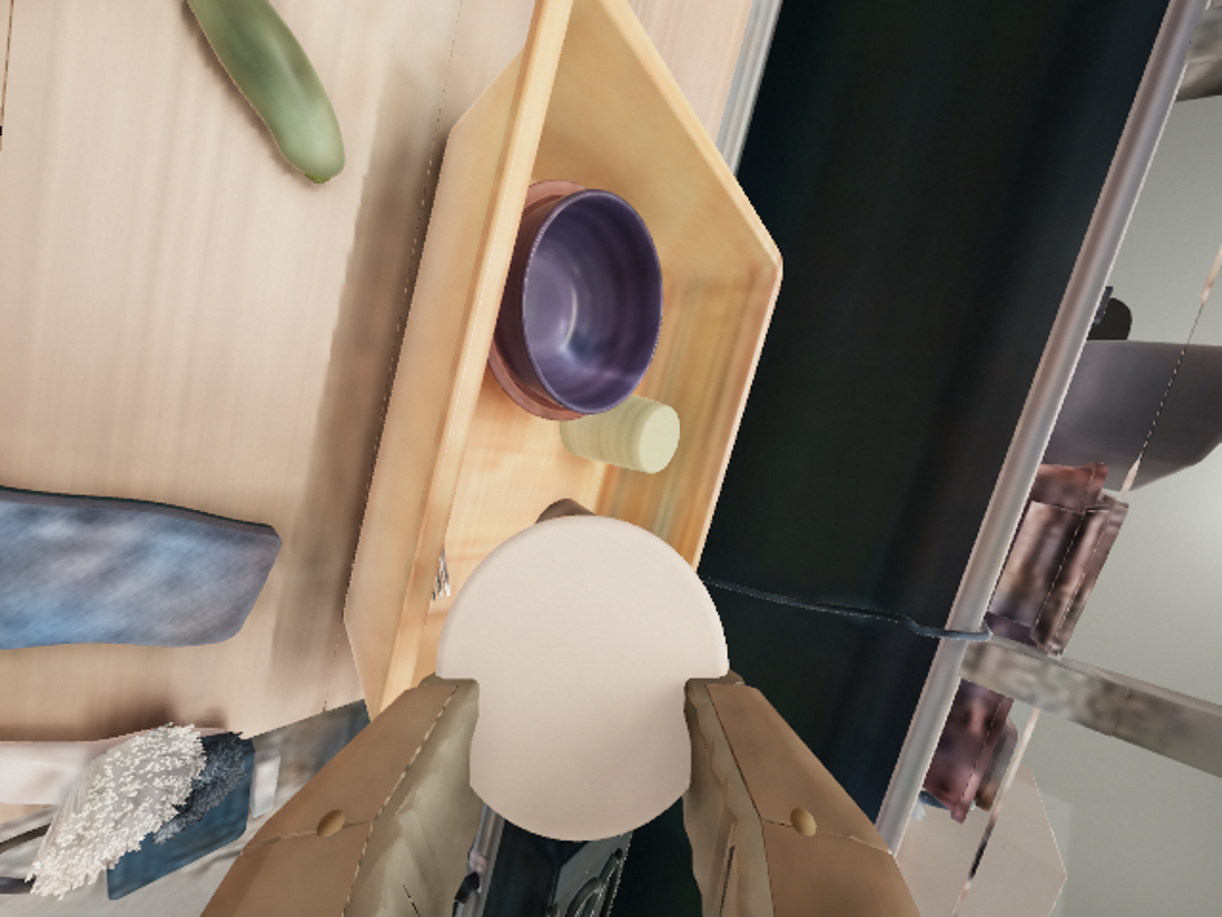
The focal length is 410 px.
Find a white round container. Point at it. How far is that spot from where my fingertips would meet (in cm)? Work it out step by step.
Where the fingertips would meet: at (585, 676), depth ≈ 9.4 cm
White round container: at (625, 606), depth ≈ 8.2 cm
Ahead = object depth - fingertip depth = 8.2 - 9.4 = -1.2 cm
Right of the fingertips ≈ 0.9 cm
Down from the fingertips ≈ -2.0 cm
Distance = √(ahead² + right² + down²) = √((-1.2)² + 0.9² + (-2.0)²) = 2.5 cm
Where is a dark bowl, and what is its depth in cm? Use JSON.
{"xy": [610, 323], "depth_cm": 35.5}
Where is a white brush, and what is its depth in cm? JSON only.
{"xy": [167, 797], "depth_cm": 20.0}
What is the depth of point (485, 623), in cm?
8.1
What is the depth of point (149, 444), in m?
0.203
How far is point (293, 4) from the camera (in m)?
0.201
